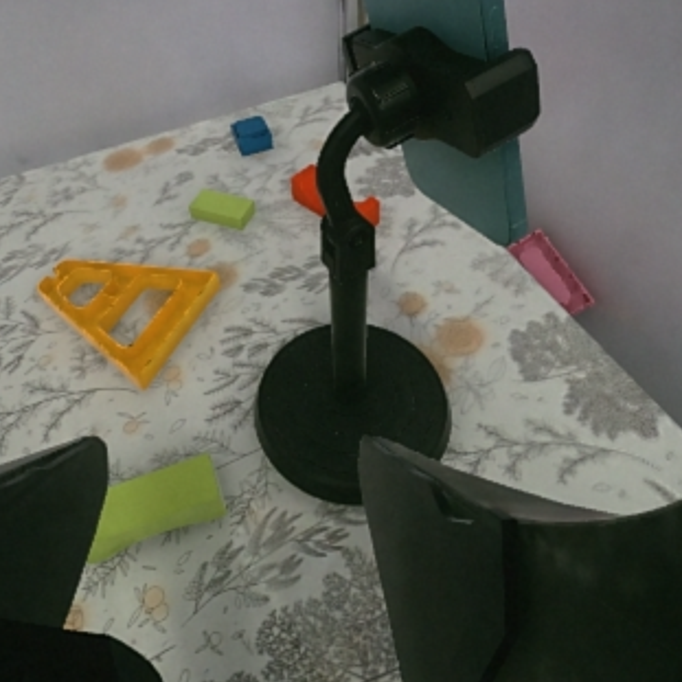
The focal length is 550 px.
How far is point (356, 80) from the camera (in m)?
0.18
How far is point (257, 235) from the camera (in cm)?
44.4
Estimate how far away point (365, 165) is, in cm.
49.1
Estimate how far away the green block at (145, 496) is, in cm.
27.5
